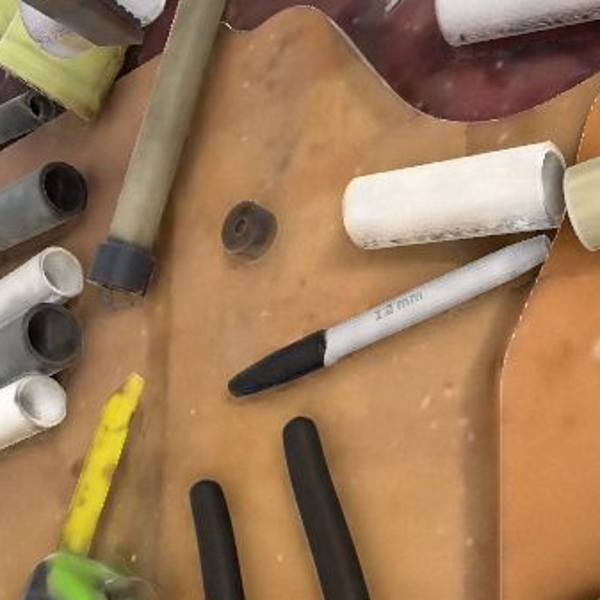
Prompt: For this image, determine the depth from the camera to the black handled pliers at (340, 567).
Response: Around 249 millimeters.

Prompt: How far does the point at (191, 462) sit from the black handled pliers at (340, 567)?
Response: Around 101 millimeters.

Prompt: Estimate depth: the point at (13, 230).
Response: Around 454 millimeters.

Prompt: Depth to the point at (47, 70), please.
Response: Around 422 millimeters.

